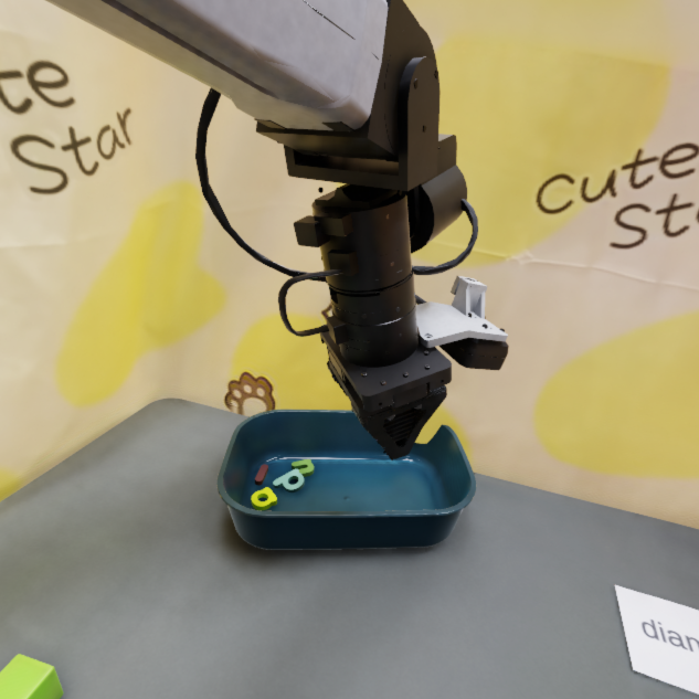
(1) Need depth of pixel (309, 177) from the camera. (in centimeters)
Solution: 24.4 cm.
(2) i need the depth for pixel (292, 570)
(in centimeters)
Solution: 39.7 cm.
(3) What distance separates the blue plastic tray located at (425, 514) from the camera? (in centimeters)
Solution: 38.0 cm.
